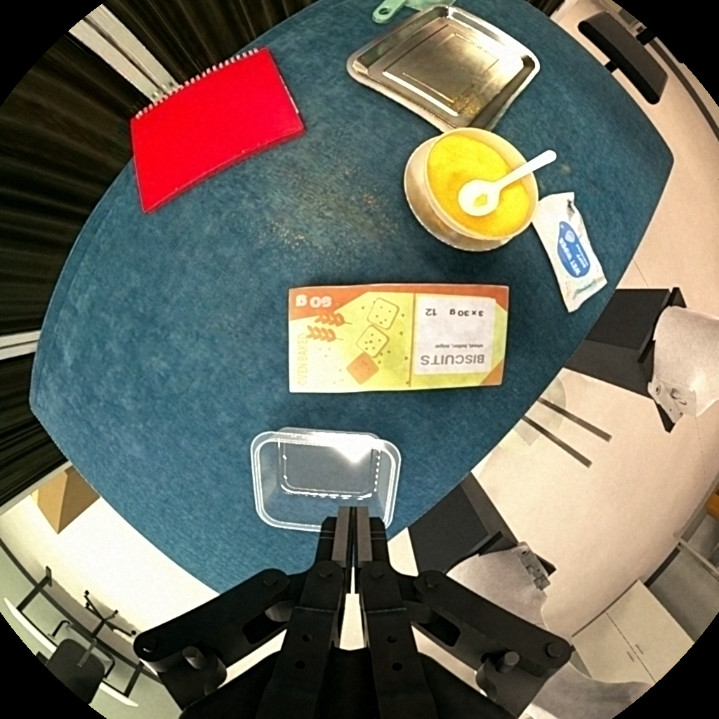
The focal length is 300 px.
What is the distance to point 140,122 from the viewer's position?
9.55 inches

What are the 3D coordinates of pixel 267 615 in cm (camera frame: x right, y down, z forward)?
(-3.3, 9.1, 7.7)

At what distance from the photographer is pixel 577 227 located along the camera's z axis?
276mm

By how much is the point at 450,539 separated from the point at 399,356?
35.1 cm

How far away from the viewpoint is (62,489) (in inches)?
26.45

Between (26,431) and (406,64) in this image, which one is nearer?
(406,64)

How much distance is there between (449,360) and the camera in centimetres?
27.0

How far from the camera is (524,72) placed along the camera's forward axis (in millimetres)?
239

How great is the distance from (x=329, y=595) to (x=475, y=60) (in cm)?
53.5

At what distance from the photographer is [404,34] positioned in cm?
23.1

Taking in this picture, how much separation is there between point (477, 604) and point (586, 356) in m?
0.612

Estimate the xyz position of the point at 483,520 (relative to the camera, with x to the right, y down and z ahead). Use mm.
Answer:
(197, 256, 407)

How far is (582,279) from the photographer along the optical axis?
29.3cm

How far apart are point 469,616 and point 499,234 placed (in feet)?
0.923

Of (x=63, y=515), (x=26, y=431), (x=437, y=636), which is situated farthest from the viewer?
(x=63, y=515)

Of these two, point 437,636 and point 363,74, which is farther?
point 363,74

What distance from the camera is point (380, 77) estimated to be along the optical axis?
25.2 centimetres
